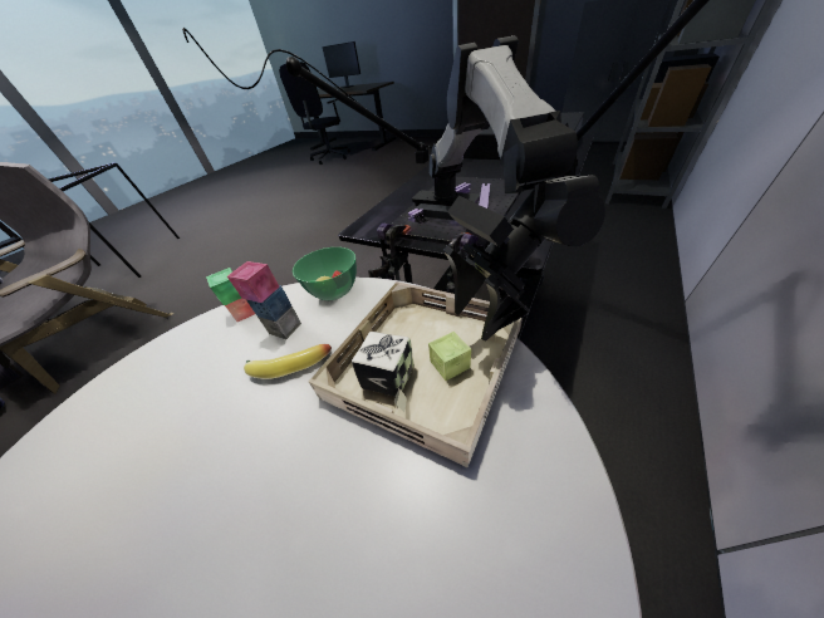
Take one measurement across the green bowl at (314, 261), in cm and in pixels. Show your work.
Real size ≈ 15.1 cm
Edge pixels: (292, 273), (356, 273)
Size in the image = 356 - 292 = 64 px
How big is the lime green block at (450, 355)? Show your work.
Real size ≈ 7.3 cm
Edge pixels: (441, 336), (459, 373)
Size in the image = √((459 - 441)² + (373 - 336)²) = 41 px
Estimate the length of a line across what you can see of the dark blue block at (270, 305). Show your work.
Real size ≈ 7.7 cm
Edge pixels: (255, 313), (288, 298)
Size in the image = √((288 - 255)² + (313 - 298)²) = 36 px
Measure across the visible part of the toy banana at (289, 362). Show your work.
Real size ≈ 15.4 cm
Edge pixels: (245, 372), (326, 354)
Size in the image = √((326 - 245)² + (372 - 354)²) = 83 px
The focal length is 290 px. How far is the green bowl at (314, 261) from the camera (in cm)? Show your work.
Distance from the camera = focal length × real size / size in the image = 290 × 15.1 / 64 = 68.4 cm
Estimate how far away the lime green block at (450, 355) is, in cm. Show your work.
Distance from the camera = focal length × real size / size in the image = 290 × 7.3 / 41 = 51.6 cm
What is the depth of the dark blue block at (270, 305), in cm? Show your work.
Distance from the camera = focal length × real size / size in the image = 290 × 7.7 / 36 = 62.0 cm
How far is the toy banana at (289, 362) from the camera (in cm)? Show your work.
Distance from the camera = focal length × real size / size in the image = 290 × 15.4 / 83 = 53.8 cm
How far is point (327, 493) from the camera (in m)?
0.41
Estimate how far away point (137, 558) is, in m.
0.38
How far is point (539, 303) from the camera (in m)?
1.70
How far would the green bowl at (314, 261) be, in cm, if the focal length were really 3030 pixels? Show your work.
Distance from the camera = focal length × real size / size in the image = 3030 × 15.1 / 64 = 714.9 cm
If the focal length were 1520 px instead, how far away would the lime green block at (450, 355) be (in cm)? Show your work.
Distance from the camera = focal length × real size / size in the image = 1520 × 7.3 / 41 = 270.6 cm
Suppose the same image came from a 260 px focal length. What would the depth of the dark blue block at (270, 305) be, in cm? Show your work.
Distance from the camera = focal length × real size / size in the image = 260 × 7.7 / 36 = 55.6 cm
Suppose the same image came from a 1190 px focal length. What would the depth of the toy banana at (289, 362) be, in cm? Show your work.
Distance from the camera = focal length × real size / size in the image = 1190 × 15.4 / 83 = 220.8 cm
